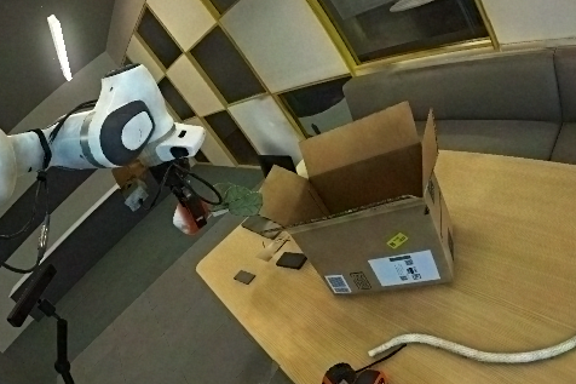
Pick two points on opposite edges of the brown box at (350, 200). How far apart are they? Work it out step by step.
Physical size ≈ 43.0 cm
Edges: (338, 126), (367, 293)
Size in pixels = √((367 − 338)² + (293 − 126)²) = 169 px
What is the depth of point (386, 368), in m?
0.662
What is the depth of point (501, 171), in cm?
84.0
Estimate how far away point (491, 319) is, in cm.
57.8
